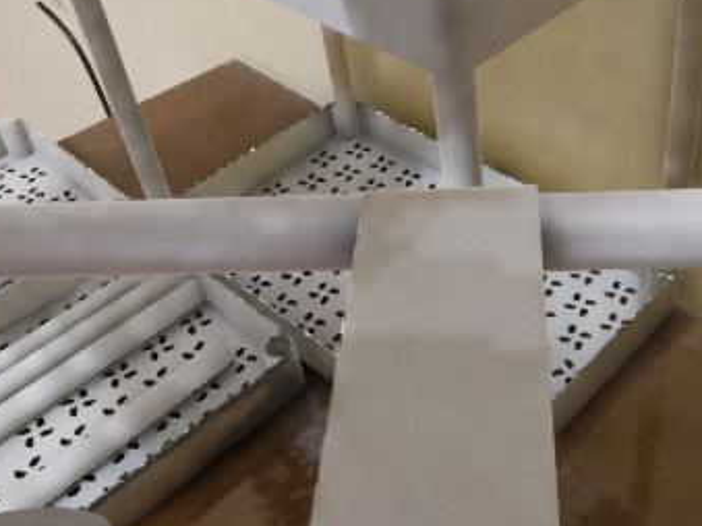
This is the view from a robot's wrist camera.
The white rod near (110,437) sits 545 mm from the camera.
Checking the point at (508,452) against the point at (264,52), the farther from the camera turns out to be the point at (264,52).
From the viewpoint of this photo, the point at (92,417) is 577 mm away.
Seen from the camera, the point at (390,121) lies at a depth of 711 mm.
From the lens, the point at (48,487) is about 529 mm away.
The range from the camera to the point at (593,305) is 577 mm.
